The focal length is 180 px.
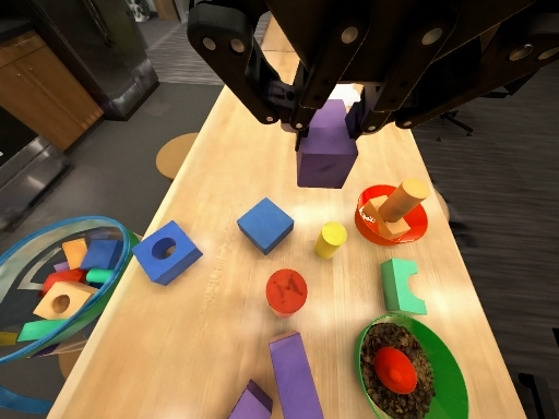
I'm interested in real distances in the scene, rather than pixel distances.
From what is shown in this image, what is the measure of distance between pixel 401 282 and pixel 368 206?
5.54 inches

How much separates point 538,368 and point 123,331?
6.443 feet

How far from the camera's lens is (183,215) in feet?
1.23

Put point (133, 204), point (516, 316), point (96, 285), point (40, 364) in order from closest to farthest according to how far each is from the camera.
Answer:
point (96, 285) < point (40, 364) < point (516, 316) < point (133, 204)

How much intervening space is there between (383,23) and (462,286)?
1.366ft

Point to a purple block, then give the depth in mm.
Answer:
(321, 156), 124 mm

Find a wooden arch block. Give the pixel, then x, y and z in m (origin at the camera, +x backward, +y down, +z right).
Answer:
(372, 210), at (-0.344, 0.001, 0.177)

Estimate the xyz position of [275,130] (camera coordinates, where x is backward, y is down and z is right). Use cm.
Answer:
(-51.7, -22.5, -1.1)

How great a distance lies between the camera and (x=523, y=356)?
1038mm

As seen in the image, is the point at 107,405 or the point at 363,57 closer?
the point at 363,57

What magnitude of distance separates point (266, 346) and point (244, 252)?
147 millimetres

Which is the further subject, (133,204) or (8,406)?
(133,204)

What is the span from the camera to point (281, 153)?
469 millimetres

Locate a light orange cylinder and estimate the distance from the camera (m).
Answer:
[406, 202], 0.270 m

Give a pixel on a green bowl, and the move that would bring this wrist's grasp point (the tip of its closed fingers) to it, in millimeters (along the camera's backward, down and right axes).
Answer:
(453, 403), offset (-49, 281, 164)

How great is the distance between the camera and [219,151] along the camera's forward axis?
1.548 ft

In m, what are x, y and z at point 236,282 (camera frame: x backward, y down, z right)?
(-0.308, 0.123, -0.073)

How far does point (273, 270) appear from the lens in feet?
1.04

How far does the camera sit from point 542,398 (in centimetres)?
88.4

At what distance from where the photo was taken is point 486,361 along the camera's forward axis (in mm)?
256

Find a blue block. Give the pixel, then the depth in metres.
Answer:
(157,267), 0.282 metres

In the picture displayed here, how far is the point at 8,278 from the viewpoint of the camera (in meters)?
0.39
